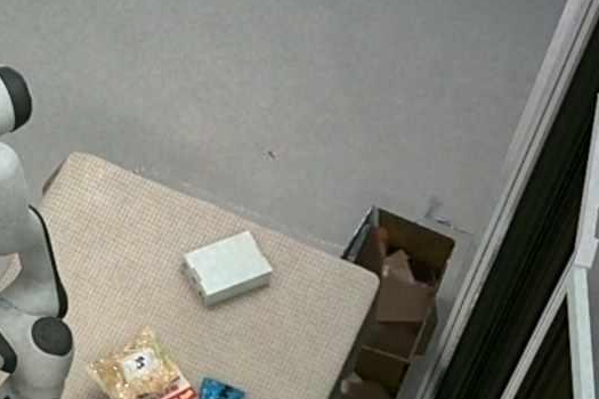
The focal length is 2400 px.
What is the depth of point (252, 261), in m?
4.27
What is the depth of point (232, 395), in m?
4.15
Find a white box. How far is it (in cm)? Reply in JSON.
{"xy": [235, 273], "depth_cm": 425.4}
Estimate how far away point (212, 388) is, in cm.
415.8
